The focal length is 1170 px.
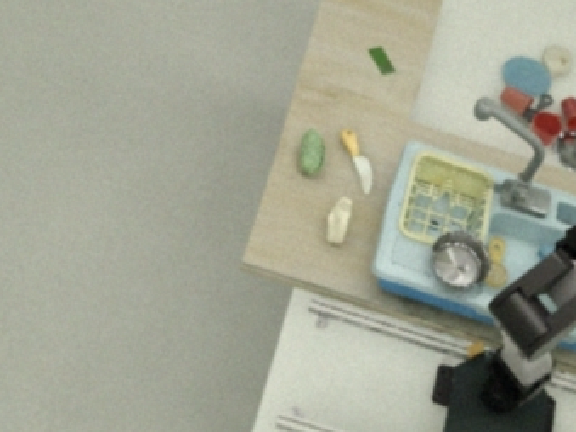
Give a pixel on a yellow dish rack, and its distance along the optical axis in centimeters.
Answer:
[456,181], 196.9 centimeters

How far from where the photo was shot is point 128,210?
2.80m

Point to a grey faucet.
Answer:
(525,198)

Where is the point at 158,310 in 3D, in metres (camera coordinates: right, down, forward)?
(-0.290, 0.212, 2.669)

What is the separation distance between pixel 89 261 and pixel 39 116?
423 mm

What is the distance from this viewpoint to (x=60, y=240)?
2722mm

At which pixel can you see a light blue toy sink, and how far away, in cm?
(520,232), 196.5 cm

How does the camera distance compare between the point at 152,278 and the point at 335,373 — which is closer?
the point at 335,373

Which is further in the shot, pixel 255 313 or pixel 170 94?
pixel 170 94

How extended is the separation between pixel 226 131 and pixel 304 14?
485 millimetres

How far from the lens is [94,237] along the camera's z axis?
274.3 cm

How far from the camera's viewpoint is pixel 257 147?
9.751ft

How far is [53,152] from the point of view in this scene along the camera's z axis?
9.355 ft

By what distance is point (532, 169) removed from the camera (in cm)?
186.9

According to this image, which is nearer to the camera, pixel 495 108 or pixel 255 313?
pixel 495 108

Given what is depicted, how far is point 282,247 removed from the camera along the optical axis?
6.312ft

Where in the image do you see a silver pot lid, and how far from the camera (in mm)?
(566, 150), 2166 mm

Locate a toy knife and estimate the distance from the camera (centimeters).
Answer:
(347, 138), 205.2 centimeters

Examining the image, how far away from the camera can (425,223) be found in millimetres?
1962

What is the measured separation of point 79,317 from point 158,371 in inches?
8.51

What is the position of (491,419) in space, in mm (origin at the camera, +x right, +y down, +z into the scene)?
(316, 315, 1806)

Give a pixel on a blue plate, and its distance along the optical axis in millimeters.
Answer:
(524, 70), 2260 millimeters

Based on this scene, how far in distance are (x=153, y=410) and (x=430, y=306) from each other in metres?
0.85
